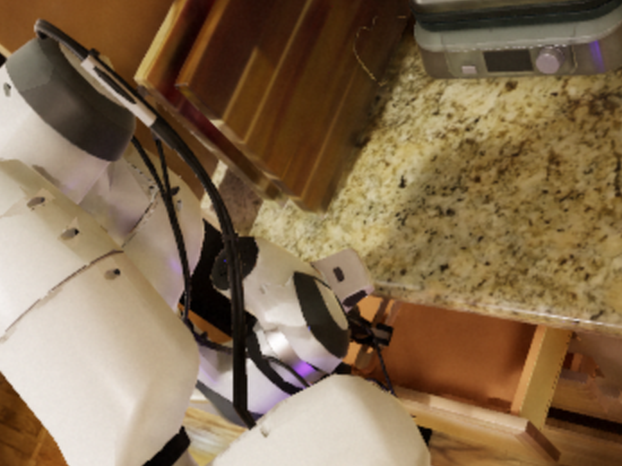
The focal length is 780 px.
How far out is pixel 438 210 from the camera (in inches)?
41.32

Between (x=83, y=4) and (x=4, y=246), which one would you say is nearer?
(x=4, y=246)

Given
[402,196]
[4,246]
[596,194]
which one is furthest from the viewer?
[402,196]

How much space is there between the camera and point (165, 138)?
0.51m

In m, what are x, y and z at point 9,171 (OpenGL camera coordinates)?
(-0.190, 0.039, -0.484)

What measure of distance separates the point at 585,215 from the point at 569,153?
0.10 meters

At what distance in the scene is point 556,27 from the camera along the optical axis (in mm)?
995

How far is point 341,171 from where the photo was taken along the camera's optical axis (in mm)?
1167

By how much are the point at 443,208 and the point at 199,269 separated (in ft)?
1.27

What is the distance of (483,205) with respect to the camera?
1017mm

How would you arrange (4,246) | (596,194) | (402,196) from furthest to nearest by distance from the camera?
(402,196) > (596,194) > (4,246)

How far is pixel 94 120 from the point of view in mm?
539

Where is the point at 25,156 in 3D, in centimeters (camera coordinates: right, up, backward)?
(-19.8, 5.3, -53.6)

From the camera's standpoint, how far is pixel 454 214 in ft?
3.39

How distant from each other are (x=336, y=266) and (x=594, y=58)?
15.84 inches

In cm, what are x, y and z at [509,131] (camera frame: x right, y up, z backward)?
(26.0, 13.1, -105.4)

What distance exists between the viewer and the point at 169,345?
1.536 feet

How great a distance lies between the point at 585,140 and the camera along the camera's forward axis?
3.241ft

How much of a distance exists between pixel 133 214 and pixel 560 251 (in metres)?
0.51

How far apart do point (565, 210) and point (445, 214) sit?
154mm

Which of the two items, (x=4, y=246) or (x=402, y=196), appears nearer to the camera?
(x=4, y=246)

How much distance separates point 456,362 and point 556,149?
0.32 meters
